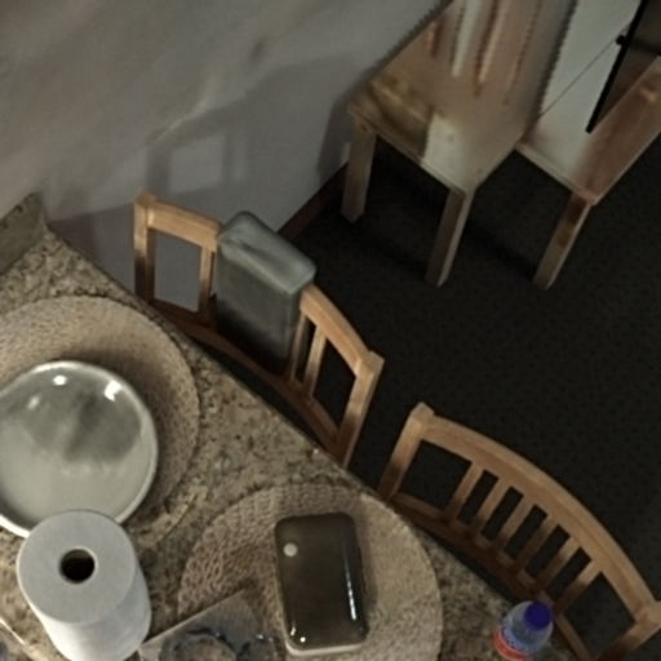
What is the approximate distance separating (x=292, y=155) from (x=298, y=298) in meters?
0.915

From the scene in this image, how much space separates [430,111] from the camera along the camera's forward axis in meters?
2.857

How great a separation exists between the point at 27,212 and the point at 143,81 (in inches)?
10.98

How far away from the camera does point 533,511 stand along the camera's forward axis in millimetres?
3028

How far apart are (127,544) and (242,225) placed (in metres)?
0.561

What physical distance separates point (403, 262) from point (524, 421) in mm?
484

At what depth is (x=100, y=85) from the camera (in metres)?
2.018

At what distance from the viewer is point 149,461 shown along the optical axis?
6.463 feet

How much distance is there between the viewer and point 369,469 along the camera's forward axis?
9.986 feet

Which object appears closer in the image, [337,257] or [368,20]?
[368,20]

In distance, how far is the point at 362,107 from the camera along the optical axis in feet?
9.351

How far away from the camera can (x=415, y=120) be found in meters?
2.845

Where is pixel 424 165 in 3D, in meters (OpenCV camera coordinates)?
(0.195, -0.343, 2.821)

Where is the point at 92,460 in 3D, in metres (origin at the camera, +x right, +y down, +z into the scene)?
(-0.350, 0.191, 1.990)

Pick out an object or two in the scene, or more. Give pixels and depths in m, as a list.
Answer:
- paper towel roll (83,621): 1.622 m
- water bottle (520,620): 1.801 m
- container (329,600): 1.852 m

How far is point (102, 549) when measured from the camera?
165.9 centimetres

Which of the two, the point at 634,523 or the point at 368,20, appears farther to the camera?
the point at 634,523

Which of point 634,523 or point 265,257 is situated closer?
point 265,257
